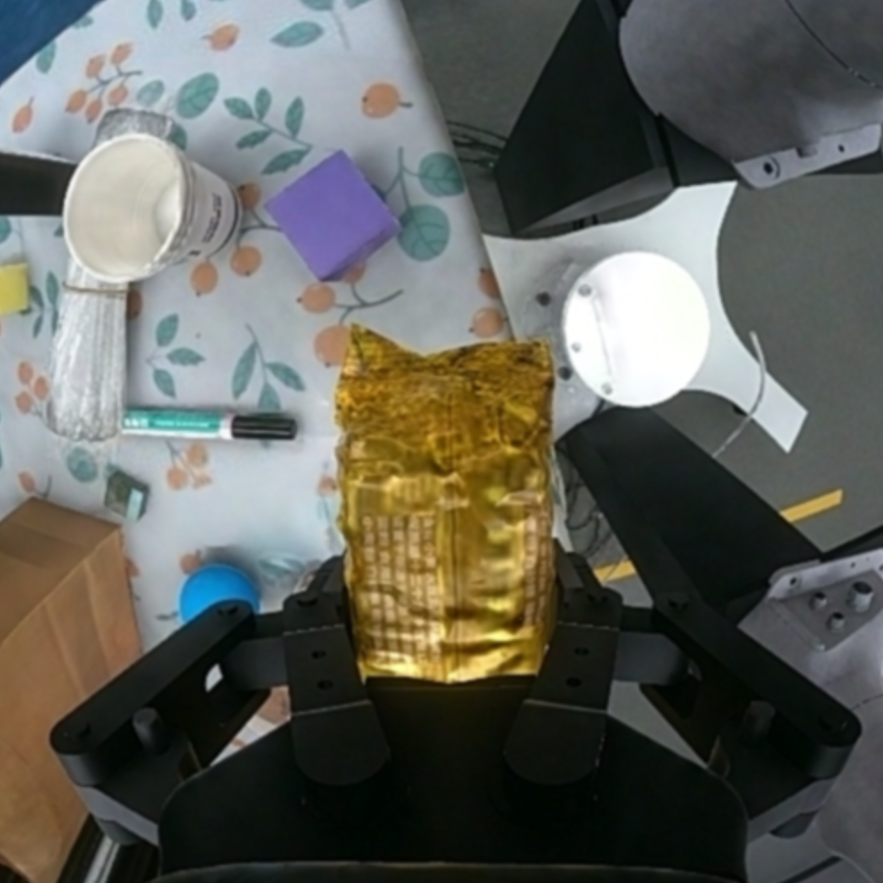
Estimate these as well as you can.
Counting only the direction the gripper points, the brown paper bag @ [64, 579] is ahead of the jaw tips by 4.2 inches.
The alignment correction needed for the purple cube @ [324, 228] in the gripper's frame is 2.6 inches left and 5.2 inches up.
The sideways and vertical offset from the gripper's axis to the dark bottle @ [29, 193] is 10.4 inches left and 7.4 inches up.
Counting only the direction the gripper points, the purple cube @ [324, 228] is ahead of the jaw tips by 4.3 inches.
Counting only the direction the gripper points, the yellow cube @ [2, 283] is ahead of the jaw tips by 4.8 inches.
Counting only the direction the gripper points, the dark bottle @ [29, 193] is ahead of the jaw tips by 3.5 inches.
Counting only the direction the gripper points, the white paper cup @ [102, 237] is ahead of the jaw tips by 3.3 inches.
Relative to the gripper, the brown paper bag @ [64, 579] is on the left.
